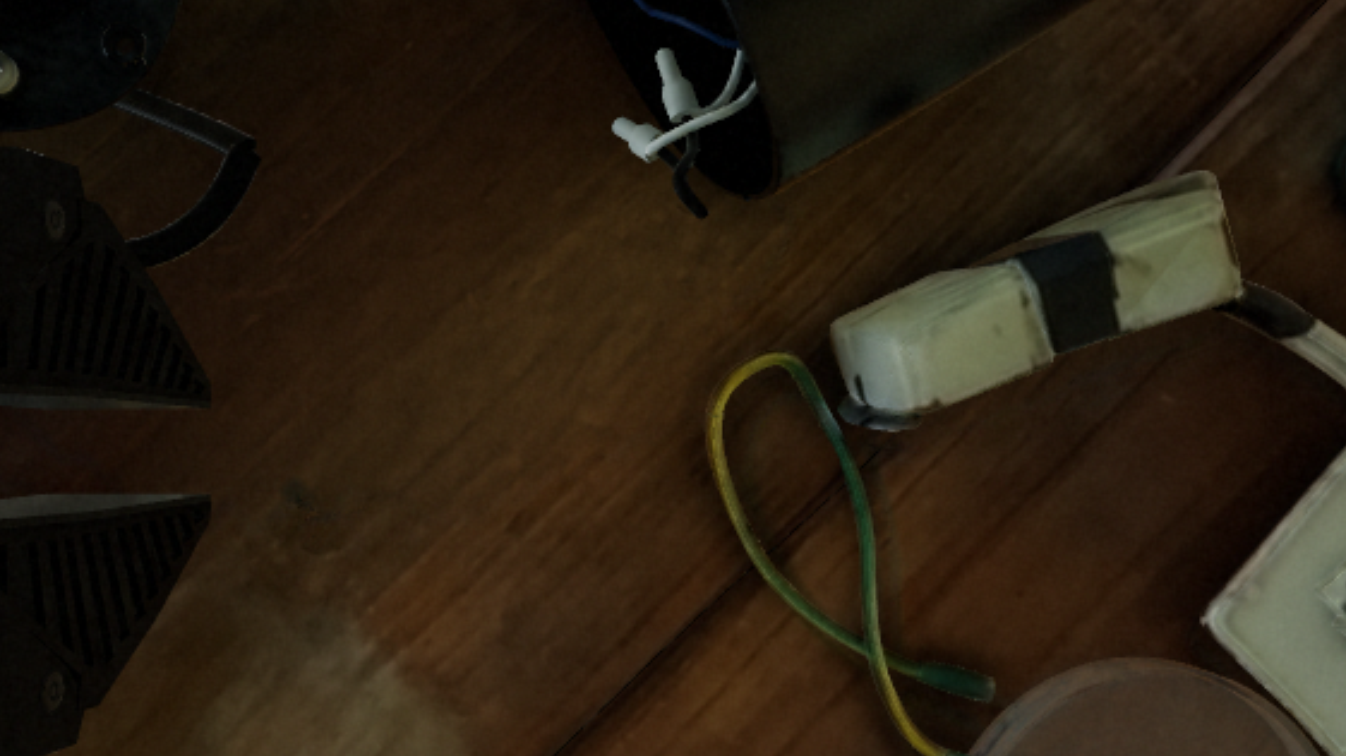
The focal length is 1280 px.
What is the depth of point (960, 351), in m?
0.290
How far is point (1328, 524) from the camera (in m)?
0.346
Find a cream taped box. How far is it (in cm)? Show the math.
Pixel: (1109, 248)
Opposite edges: (845, 381), (1228, 226)
Size in the image = √((1228 - 845)² + (381 - 226)²) = 413 px
Physical size ≈ 9.6 cm
Distance = focal length · physical size / size in the image = 1280 · 9.6 / 413 = 29.8 cm
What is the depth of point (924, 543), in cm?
34.3
